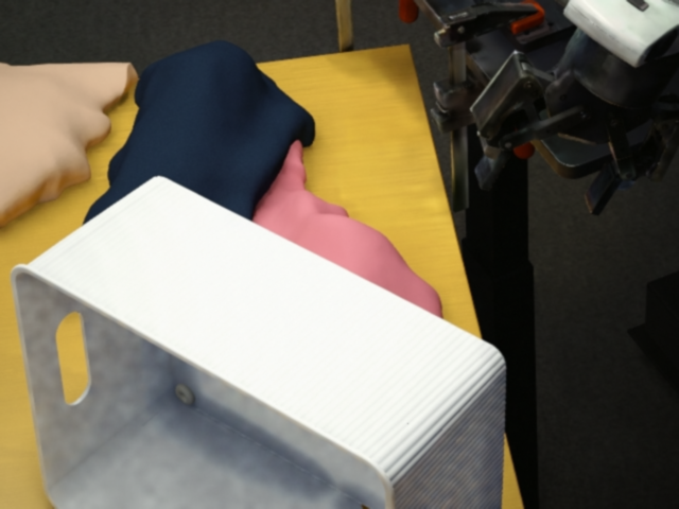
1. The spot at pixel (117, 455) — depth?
approximately 2.05 metres
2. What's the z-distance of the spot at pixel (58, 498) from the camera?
approximately 2.02 metres
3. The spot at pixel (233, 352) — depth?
approximately 1.76 metres
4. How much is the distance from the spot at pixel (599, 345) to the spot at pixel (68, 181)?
approximately 1.05 metres
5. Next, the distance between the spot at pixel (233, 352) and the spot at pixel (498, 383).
approximately 0.20 metres
